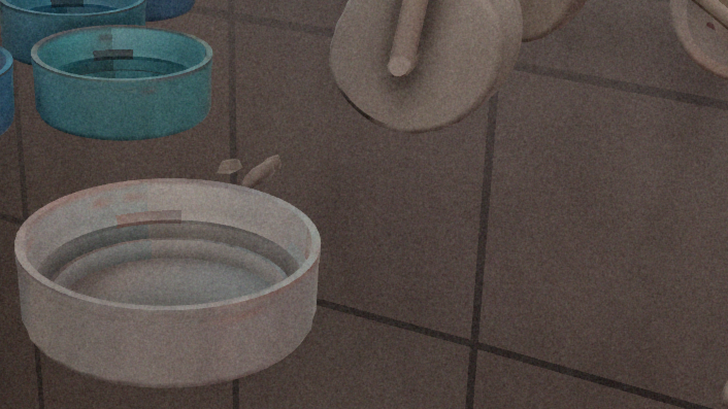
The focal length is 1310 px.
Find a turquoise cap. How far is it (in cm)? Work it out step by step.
Location: (74, 77)
Opposite edges: (34, 82), (211, 82)
Apparent size = 211 − 34 = 177 px
Physical size ≈ 3.2 cm
Distance from the camera = focal length × physical size / apparent size = 1310 × 3.2 / 177 = 23.7 cm
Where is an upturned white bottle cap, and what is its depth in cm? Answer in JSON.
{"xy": [239, 263], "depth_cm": 19.0}
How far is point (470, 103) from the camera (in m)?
0.24
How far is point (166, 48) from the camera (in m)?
0.26
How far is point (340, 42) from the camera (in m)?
0.24
